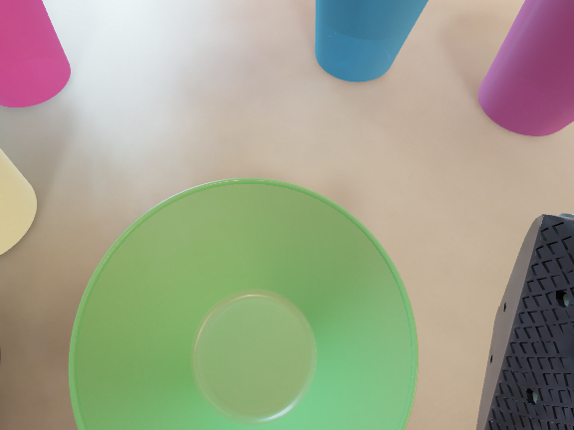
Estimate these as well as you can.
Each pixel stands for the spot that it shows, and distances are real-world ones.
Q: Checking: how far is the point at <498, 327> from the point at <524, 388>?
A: 1.6 cm
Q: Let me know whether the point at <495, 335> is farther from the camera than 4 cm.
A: yep
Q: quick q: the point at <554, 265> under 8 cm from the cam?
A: yep
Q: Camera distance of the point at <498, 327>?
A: 7.2 cm
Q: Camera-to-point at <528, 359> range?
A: 5.7 cm
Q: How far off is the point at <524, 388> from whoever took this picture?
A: 5.8 cm
